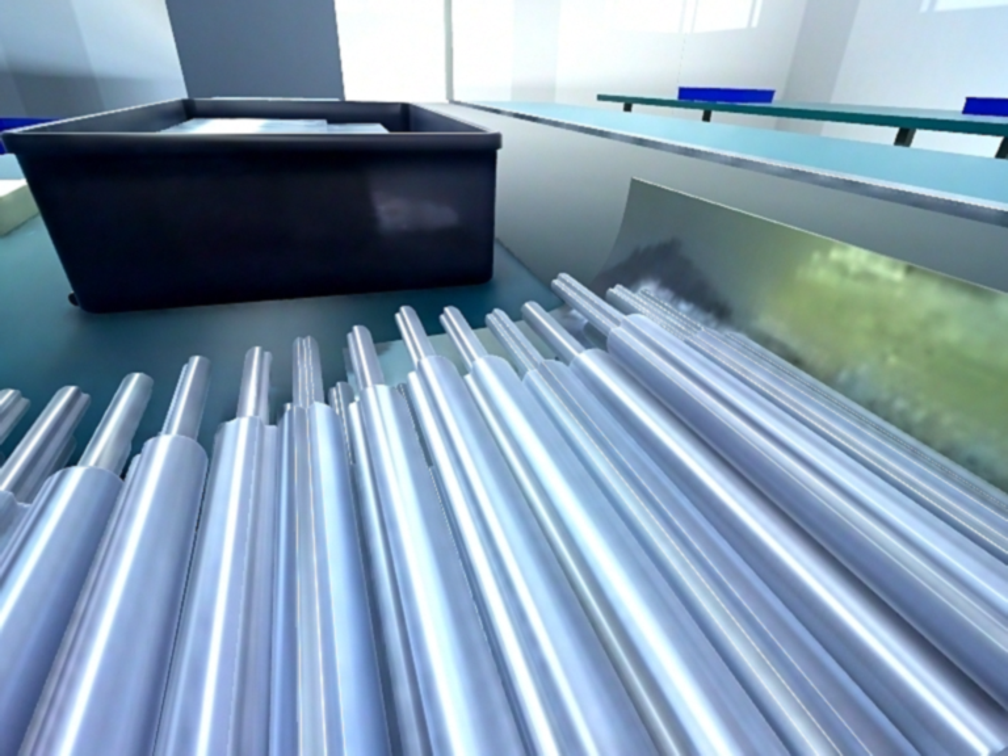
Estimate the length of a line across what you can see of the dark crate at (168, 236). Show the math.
Real size: about 16.0 cm
Opposite edges: (39, 213), (495, 178)
Size in the image = sqrt((495 - 39)^2 + (213 - 178)^2) = 457 px
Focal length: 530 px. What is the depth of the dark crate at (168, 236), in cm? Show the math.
Depth = focal length * real size / size in the image = 530 * 16.0 / 457 = 18.6 cm
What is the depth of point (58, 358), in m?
0.168
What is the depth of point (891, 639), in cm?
6.0
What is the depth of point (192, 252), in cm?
19.7
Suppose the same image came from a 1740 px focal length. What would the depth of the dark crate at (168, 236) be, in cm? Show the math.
Depth = focal length * real size / size in the image = 1740 * 16.0 / 457 = 60.9 cm
